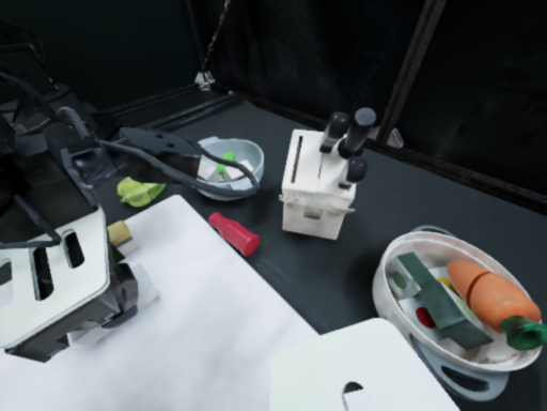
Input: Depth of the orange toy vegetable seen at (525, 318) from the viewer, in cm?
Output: Roughly 15.1 centimetres.
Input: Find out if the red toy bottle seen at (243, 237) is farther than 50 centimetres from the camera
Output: No.
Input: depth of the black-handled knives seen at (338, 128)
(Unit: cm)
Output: Roughly 15.5 centimetres.
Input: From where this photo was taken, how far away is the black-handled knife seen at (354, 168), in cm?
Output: Roughly 14.6 centimetres.
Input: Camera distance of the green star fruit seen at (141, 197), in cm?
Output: Roughly 32.1 centimetres.
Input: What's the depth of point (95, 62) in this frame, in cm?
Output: Roughly 50.4 centimetres.
